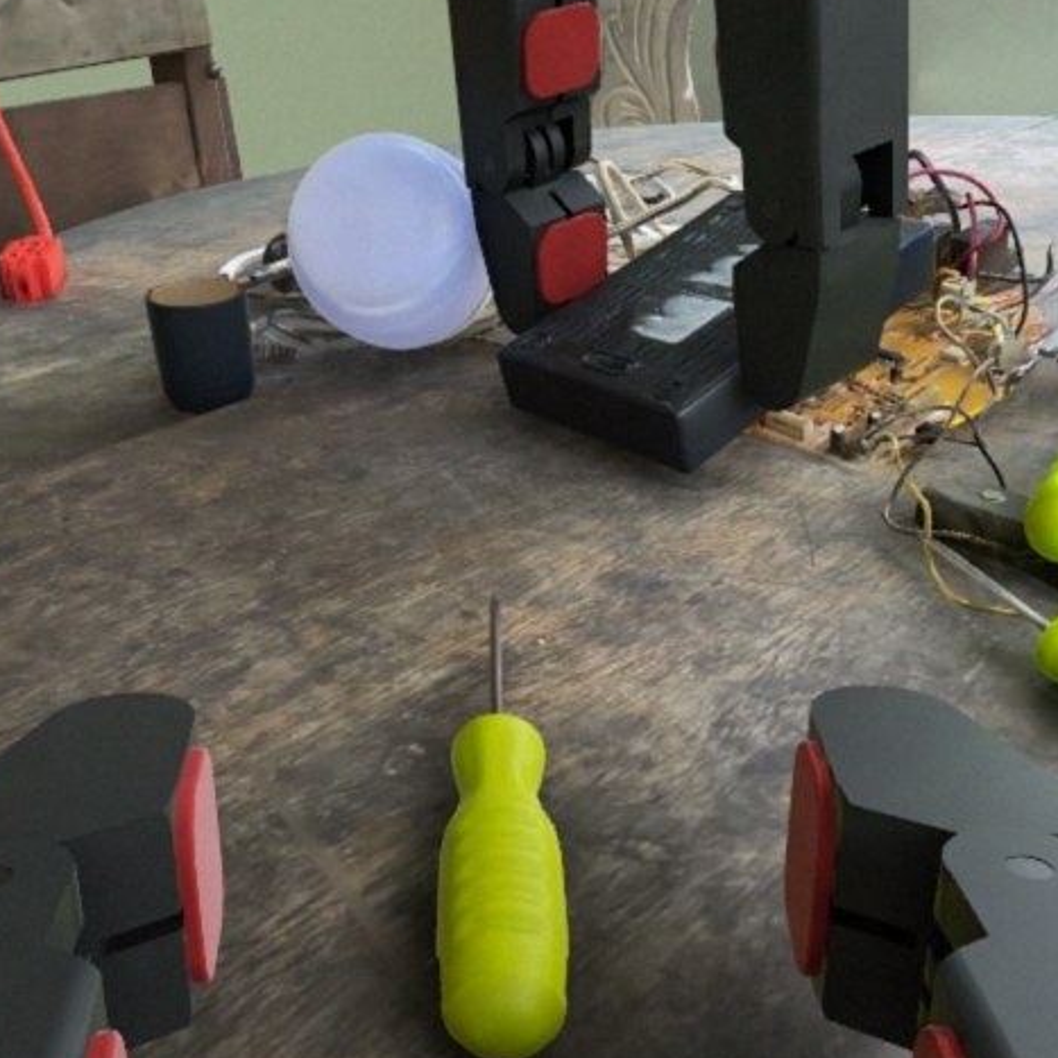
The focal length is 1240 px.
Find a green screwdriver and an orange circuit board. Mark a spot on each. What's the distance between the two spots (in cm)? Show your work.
Green screwdriver: at (492, 948), depth ≈ 21.0 cm
Orange circuit board: at (954, 372), depth ≈ 47.2 cm
Difference in the image plane ≈ 23.7 cm
Depth difference = 47.2 − 21.0 = 26.2 cm
Total distance = √(difference in the image plane² + depth difference²) = √(23.7² + 26.2²) = 35.3 cm
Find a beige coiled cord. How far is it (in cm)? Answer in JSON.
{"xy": [615, 261], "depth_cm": 58.7}
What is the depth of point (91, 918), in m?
0.18
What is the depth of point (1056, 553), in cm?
33.9
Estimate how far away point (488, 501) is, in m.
0.41
